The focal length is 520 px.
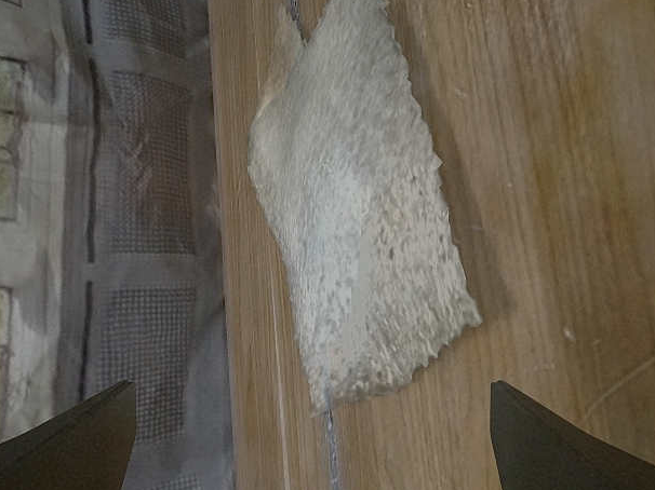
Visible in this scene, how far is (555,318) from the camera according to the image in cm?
21.0

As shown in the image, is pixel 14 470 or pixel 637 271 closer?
pixel 14 470

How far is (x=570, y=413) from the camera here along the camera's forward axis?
20.4 cm

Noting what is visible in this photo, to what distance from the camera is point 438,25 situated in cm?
27.2

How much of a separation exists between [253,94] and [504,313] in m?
0.388

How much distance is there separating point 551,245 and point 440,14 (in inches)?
5.47

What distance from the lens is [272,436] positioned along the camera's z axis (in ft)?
1.650

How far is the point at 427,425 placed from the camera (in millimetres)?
286

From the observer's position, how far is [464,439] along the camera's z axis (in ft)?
0.852

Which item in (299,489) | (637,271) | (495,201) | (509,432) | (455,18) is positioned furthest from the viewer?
(299,489)

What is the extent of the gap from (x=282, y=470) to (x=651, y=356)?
0.383 metres

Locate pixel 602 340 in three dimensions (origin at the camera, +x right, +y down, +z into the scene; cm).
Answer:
(10.2, 3.6, 19.1)

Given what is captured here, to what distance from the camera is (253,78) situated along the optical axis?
1.756 feet

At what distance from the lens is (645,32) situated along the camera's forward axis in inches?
6.89

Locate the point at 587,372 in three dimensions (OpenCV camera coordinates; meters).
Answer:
(0.100, 0.049, 0.197)

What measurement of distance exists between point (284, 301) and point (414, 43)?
259 millimetres

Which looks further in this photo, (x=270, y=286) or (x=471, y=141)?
(x=270, y=286)

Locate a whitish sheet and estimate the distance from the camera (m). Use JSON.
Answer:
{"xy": [331, 152], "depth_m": 0.319}
